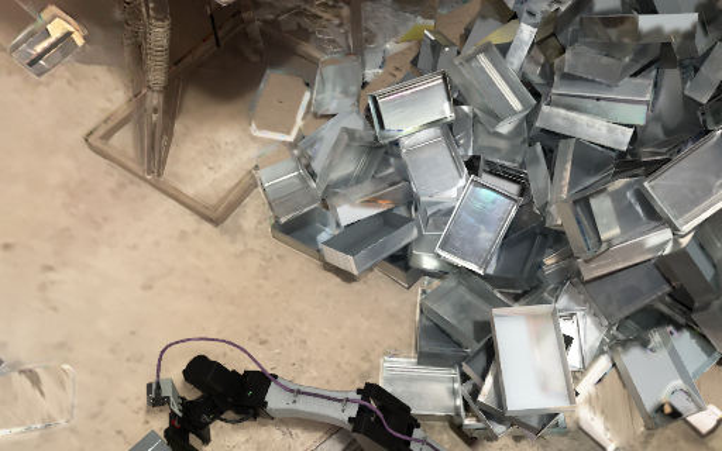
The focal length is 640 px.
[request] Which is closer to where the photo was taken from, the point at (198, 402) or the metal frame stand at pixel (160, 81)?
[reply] The point at (198, 402)
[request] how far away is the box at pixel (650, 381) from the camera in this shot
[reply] 1.49 m
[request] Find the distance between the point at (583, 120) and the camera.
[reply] 1.40 m
